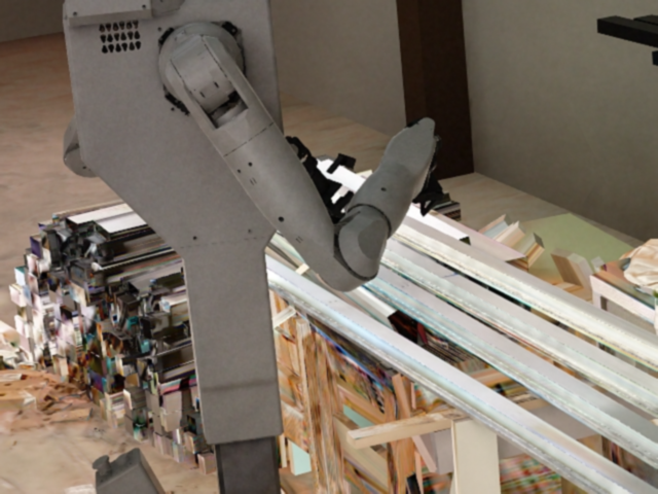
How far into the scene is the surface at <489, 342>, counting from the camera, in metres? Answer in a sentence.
The distance between the lens and the surface at <489, 342> is 3.63 m.
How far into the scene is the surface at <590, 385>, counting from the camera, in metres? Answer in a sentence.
The distance between the lens and the surface at <590, 385> is 3.46 m.
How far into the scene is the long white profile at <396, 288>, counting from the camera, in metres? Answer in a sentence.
The distance between the lens and the long white profile at <396, 288> is 3.99 m.
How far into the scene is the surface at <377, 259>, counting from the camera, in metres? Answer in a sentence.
The distance between the lens and the surface at <377, 259> is 3.59 m.
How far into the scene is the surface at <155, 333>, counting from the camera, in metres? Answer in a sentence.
The distance between the lens and the surface at <155, 333> is 5.53 m.
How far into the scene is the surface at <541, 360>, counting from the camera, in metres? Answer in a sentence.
The distance between the lens and the surface at <541, 360> is 3.52 m.
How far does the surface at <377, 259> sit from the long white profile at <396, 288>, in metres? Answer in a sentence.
As the crow flies, the long white profile at <396, 288> to the surface at <377, 259> is 0.41 m.
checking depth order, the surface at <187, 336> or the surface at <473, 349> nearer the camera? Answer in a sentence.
Between the surface at <187, 336> and the surface at <473, 349>, the one closer to the camera is the surface at <473, 349>.
